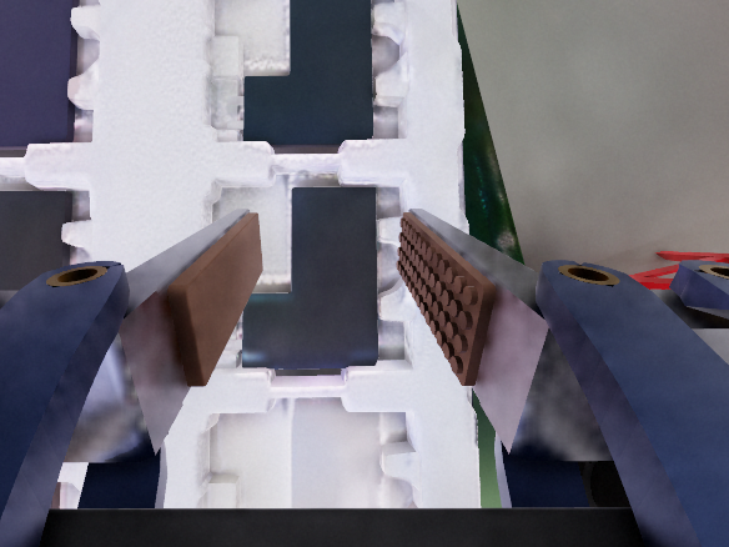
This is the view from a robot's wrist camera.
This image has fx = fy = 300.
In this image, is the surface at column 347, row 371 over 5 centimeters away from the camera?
Yes
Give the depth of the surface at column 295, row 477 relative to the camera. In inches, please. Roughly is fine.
5
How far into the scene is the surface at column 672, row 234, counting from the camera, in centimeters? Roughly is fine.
117
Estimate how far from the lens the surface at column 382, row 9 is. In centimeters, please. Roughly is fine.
13
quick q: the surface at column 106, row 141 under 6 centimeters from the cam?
No
